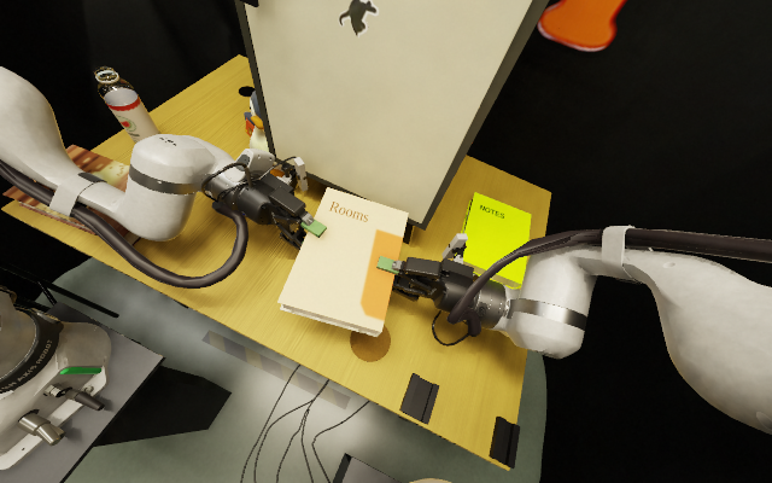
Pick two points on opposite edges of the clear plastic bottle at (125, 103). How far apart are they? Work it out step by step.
True size ≈ 6.7 cm
Edges: (112, 112), (137, 95)
Apparent size = √((137 − 112)² + (112 − 95)²) = 30 px
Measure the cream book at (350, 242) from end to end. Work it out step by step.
True size ≈ 24.0 cm
Edges: (327, 323), (363, 199)
Apparent size = √((363 − 327)² + (323 − 199)²) = 129 px
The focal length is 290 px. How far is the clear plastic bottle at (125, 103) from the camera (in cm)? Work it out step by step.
Depth = focal length × true size / apparent size = 290 × 6.7 / 30 = 64.8 cm
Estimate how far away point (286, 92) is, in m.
0.513
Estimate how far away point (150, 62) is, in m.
1.105
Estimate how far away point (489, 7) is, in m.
0.313
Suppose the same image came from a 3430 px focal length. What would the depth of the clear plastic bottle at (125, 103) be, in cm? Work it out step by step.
Depth = focal length × true size / apparent size = 3430 × 6.7 / 30 = 766.0 cm
